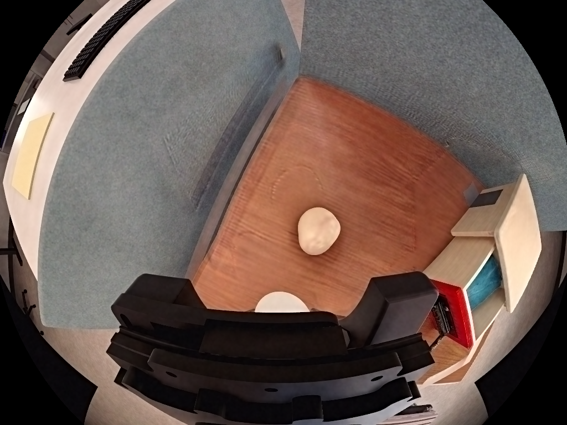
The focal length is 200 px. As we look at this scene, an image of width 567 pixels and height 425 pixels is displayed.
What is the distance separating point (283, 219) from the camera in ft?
0.77

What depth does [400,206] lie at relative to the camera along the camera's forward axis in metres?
0.23

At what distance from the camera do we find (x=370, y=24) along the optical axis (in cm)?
13.2

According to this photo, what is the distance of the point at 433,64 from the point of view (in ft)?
0.45

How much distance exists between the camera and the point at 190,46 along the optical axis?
0.16 meters

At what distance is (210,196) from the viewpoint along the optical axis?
0.30m

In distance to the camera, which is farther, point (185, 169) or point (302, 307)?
point (185, 169)

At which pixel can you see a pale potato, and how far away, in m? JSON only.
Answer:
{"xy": [323, 228], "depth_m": 0.198}

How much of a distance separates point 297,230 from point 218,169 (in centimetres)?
16.0

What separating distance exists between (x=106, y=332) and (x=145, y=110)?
1620 mm

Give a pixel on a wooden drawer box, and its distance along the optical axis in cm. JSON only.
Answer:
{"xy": [508, 206], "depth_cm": 13.8}

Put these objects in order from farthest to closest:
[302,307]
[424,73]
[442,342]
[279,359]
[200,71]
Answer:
[442,342], [200,71], [424,73], [302,307], [279,359]

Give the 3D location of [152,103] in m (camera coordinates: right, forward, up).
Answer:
(-0.142, 0.163, 0.119)

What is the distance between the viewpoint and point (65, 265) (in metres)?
0.12

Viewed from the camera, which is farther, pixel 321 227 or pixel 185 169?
pixel 185 169

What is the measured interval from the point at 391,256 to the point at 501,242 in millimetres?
150

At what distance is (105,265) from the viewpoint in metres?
0.17

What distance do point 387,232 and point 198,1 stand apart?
0.38 m

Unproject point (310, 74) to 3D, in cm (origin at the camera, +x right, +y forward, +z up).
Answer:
(4.2, 25.7, 21.2)
